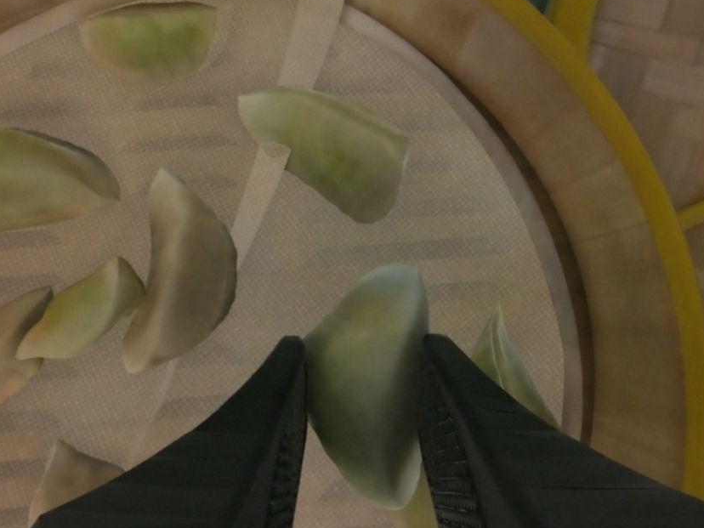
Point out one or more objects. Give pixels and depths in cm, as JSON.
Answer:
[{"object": "green dumpling", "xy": [367, 384], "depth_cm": 10.1}, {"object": "greyish brown dumpling", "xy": [158, 327], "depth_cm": 12.9}]

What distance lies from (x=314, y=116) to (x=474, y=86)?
0.057 meters

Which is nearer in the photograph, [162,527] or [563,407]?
[162,527]

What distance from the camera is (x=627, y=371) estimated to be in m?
0.142

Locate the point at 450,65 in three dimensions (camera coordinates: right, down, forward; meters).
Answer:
(0.032, -0.065, 0.162)

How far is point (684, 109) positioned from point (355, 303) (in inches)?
5.61

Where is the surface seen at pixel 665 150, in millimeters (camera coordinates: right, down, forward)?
(108, -40, 175)

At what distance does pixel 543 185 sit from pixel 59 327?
15.0cm

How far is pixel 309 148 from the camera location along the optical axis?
0.146m

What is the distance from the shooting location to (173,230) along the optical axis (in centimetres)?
13.9

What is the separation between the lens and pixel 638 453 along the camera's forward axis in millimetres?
135

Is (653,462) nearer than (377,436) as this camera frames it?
No

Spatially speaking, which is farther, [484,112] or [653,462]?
[484,112]

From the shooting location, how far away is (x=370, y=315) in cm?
11.0

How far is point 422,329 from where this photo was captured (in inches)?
4.31

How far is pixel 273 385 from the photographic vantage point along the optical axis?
3.56 inches

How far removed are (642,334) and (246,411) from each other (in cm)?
10.8

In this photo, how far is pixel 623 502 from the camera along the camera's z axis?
0.183 feet
